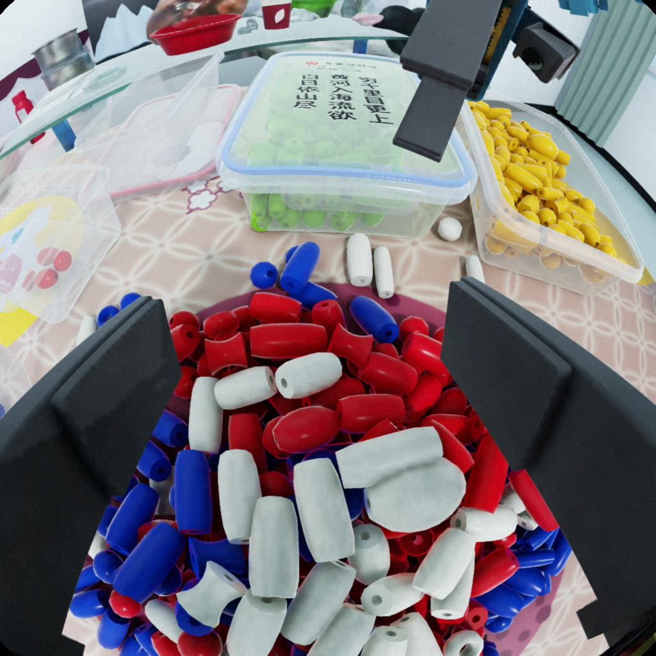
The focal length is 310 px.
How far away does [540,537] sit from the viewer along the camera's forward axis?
8.8cm

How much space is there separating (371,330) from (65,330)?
0.645ft

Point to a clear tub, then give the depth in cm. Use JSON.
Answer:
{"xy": [53, 211], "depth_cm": 19.9}

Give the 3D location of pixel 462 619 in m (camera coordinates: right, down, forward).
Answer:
(0.052, 0.114, 0.076)

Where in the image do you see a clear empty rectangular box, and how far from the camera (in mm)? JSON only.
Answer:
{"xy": [156, 131], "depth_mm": 156}

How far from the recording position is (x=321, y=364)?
11.4 cm

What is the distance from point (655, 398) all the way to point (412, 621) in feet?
0.863

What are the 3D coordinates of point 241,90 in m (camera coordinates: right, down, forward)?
(-0.110, -0.300, 0.305)

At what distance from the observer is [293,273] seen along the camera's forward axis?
15.2 cm

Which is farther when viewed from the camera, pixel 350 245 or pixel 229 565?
pixel 350 245

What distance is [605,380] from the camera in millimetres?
31

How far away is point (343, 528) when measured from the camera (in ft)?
0.250

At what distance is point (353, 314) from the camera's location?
159 millimetres

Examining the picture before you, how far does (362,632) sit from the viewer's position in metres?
0.063

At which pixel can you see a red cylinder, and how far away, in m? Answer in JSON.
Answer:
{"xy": [323, 424], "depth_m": 0.103}

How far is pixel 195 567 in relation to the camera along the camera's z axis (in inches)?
2.91

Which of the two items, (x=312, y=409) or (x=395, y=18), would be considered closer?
(x=312, y=409)

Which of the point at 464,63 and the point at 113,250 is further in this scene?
the point at 113,250

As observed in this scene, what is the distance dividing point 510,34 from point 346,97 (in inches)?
4.80

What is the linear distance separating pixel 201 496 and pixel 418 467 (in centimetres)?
7.4
